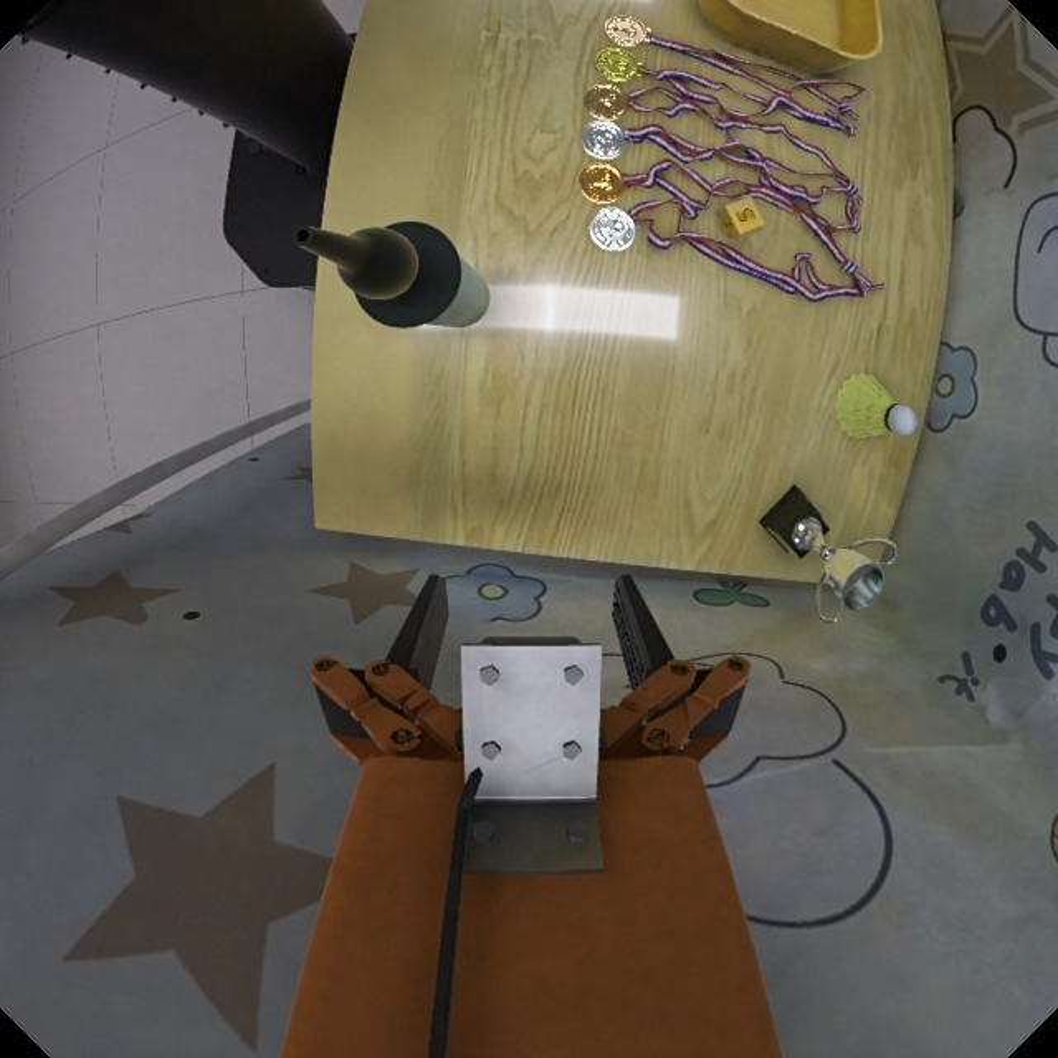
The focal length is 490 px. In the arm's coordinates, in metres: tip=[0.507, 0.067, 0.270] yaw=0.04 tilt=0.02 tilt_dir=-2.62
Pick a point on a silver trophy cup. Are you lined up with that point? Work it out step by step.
Silver trophy cup: at (795, 518)
Spot straight below the gripper: (534, 460)
Offset right in the picture ≈ 0.235 m
Offset up in the picture ≈ -0.036 m
Picture right, in the arm's axes = (cos(yaw), sin(yaw)) = (cos(0.04), sin(0.04)) = (0.999, 0.040)
Picture up, in the arm's axes = (-sin(yaw), cos(yaw)) = (-0.040, 0.999)
Move = offset right × picture right + offset up × picture up = 0.235 × (0.999, 0.040) + (-0.036) × (-0.040, 0.999) = (0.236, -0.027) m
New position = tip + move = (0.507, 0.067) + (0.236, -0.027) = (0.743, 0.040) m
Distance to move = √(0.236² + (-0.027)²) = 0.238 m
Lined up (within 0.02 m)? 0.238 ≥ 0.02, so no
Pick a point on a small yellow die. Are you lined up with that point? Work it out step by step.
Small yellow die: at (749, 217)
Spot straight below the gripper: (534, 460)
Offset right in the picture ≈ 0.171 m
Offset up in the picture ≈ 0.216 m
Picture right, in the arm's axes = (cos(yaw), sin(yaw)) = (cos(0.04), sin(0.04)) = (0.999, 0.040)
Picture up, in the arm's axes = (-sin(yaw), cos(yaw)) = (-0.040, 0.999)
Move = offset right × picture right + offset up × picture up = 0.171 × (0.999, 0.040) + 0.216 × (-0.040, 0.999) = (0.162, 0.223) m
New position = tip + move = (0.507, 0.067) + (0.162, 0.223) = (0.669, 0.290) m
Distance to move = √(0.162² + 0.223²) = 0.276 m
Lined up (within 0.02 m)? 0.276 ≥ 0.02, so no
